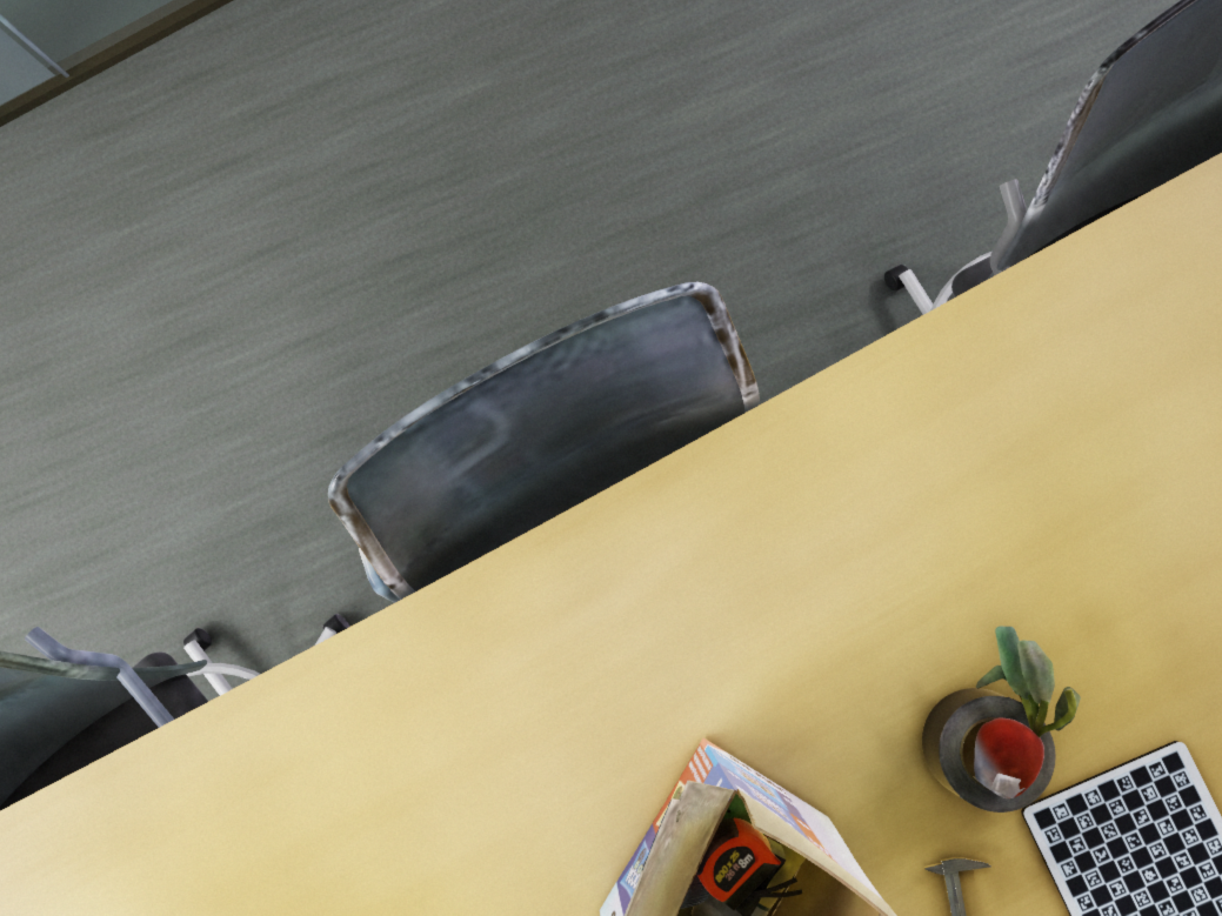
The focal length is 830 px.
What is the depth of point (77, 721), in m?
1.262
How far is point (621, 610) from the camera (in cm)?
100.4
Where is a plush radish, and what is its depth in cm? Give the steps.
Position in the image: (1003, 770)
Edges: (994, 792), (1042, 650)
Span in pixels = √((1042 - 994)² + (792 - 650)²) = 150 px
True span ≈ 15.9 cm
Depth = focal length × true span / span in pixels = 830 × 15.9 / 150 = 88.0 cm
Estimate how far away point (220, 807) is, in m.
1.003
